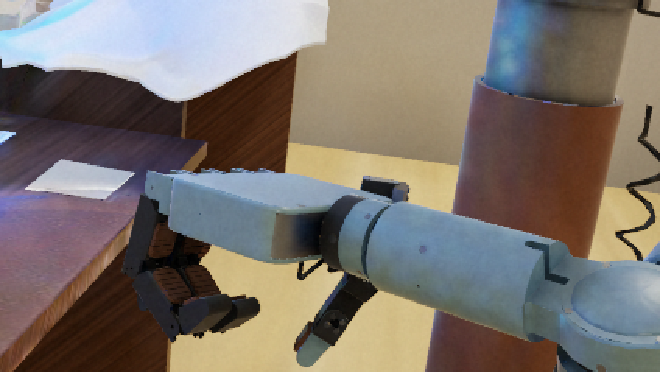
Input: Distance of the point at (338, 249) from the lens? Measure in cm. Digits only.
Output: 43.5
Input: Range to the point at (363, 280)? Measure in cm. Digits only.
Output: 52.8
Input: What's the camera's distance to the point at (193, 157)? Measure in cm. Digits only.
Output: 124.9
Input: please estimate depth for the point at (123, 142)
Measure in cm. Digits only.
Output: 126.9
